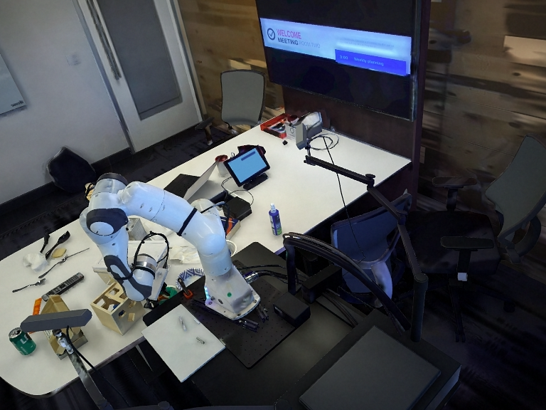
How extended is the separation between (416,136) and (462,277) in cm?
83.7

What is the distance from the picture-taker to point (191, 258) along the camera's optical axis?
7.026 feet

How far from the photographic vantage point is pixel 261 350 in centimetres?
147.5

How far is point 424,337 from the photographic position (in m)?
2.45

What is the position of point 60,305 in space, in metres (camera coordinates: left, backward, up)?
(0.930, -1.859, -0.441)

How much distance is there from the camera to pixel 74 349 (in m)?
1.06

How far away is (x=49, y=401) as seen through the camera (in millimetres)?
2467

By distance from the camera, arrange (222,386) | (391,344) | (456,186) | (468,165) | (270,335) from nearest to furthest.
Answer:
(391,344) < (222,386) < (270,335) < (456,186) < (468,165)

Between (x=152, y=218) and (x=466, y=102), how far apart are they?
1.97m

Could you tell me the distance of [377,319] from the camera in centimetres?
142.5

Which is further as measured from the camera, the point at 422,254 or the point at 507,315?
the point at 507,315

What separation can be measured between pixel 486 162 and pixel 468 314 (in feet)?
3.00

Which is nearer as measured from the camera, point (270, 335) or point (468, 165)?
point (270, 335)

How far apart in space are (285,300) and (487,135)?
1.66m

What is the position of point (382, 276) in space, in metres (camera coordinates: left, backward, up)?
(-0.567, -2.188, -0.369)

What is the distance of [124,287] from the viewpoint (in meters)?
1.54

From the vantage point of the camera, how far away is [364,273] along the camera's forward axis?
4.375ft
